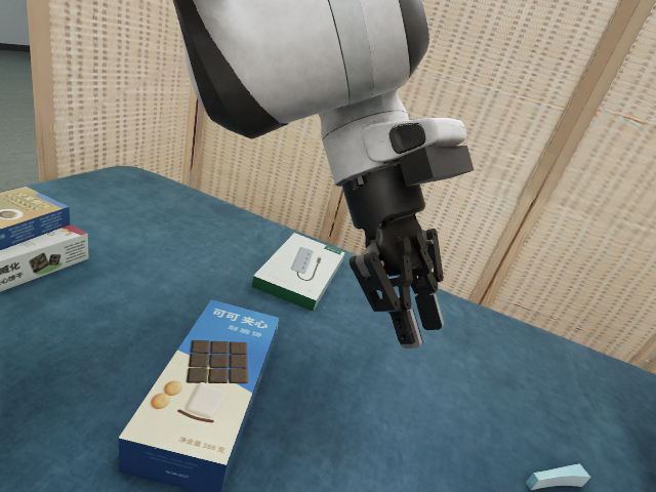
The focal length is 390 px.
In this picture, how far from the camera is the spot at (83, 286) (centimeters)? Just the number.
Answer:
54.7
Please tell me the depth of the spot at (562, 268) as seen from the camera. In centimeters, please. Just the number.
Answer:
103.2
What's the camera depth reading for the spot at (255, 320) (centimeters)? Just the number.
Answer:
50.0
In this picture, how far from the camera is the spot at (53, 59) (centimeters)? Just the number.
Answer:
73.7
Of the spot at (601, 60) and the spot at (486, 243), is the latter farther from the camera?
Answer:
yes
